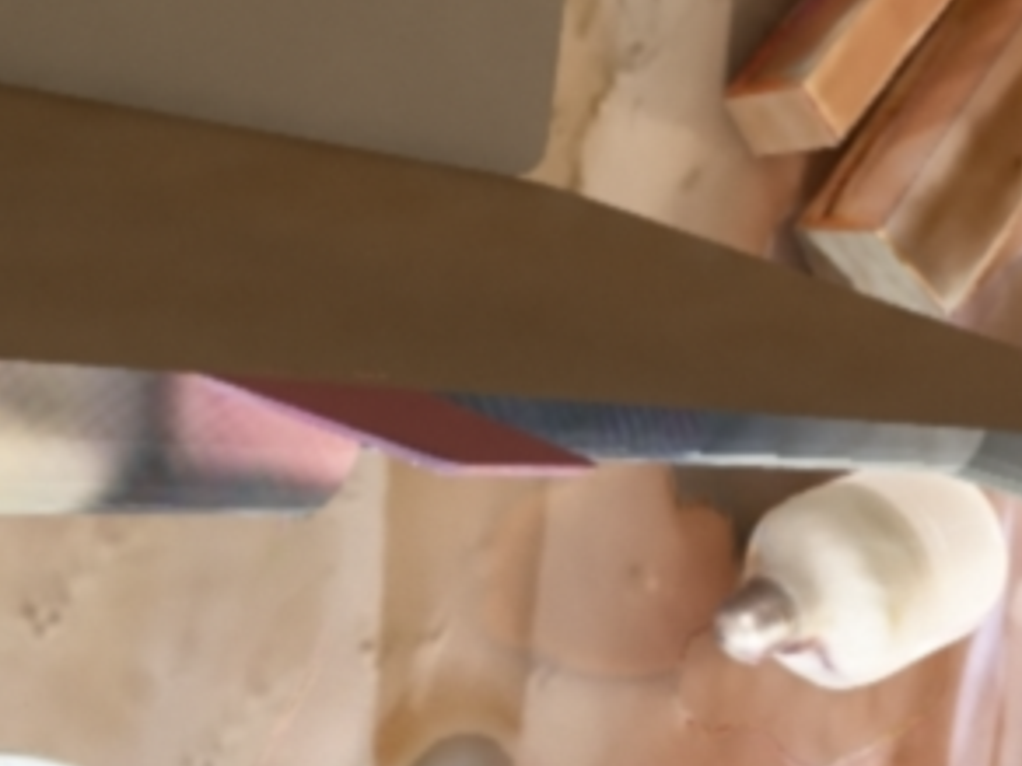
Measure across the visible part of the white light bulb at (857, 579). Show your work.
Actual size ≈ 7.2 cm
Edges: (813, 490), (901, 667)
Size in the image = √((901 − 813)² + (667 − 490)²) = 198 px
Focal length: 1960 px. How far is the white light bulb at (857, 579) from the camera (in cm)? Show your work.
Distance = focal length × actual size / size in the image = 1960 × 7.2 / 198 = 71.3 cm
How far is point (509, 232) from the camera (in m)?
0.423
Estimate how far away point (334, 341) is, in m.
0.253
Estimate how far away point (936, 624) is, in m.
0.720
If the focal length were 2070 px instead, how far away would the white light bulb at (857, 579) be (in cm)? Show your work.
Distance = focal length × actual size / size in the image = 2070 × 7.2 / 198 = 75.3 cm
